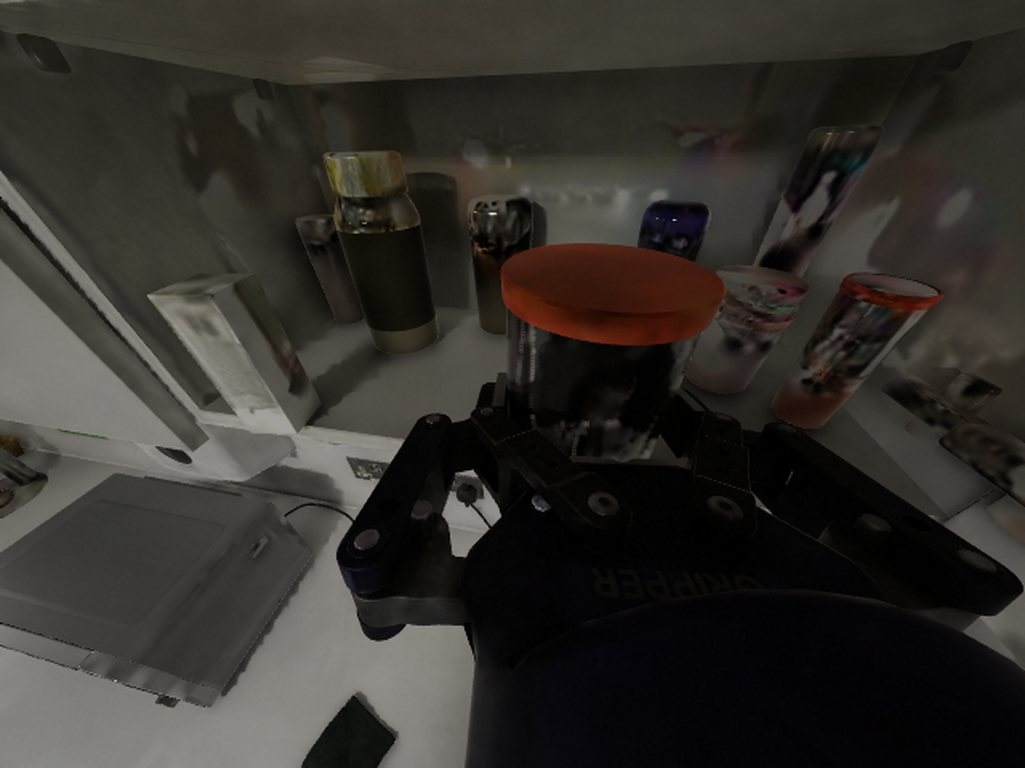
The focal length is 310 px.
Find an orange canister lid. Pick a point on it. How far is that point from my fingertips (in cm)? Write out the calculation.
Where the fingertips would meet: pixel (577, 385), depth ~ 16.6 cm
Orange canister lid: pixel (590, 280), depth ~ 10.2 cm
Ahead = object depth - fingertip depth = 10.2 - 16.6 = -6.4 cm
Right of the fingertips ~ -0.8 cm
Down from the fingertips ~ -3.5 cm
Straight-line distance = sqrt(ahead**2 + right**2 + down**2) = sqrt((-6.4)**2 + (-0.8)**2 + (-3.5)**2) = 7.3 cm
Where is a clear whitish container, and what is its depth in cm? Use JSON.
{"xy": [234, 311], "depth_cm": 19.8}
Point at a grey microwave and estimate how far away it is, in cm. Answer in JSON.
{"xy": [172, 562], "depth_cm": 58.0}
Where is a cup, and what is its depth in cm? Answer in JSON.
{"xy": [820, 367], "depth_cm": 22.6}
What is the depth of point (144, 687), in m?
0.49
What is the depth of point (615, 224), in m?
0.35
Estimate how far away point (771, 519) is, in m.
0.07
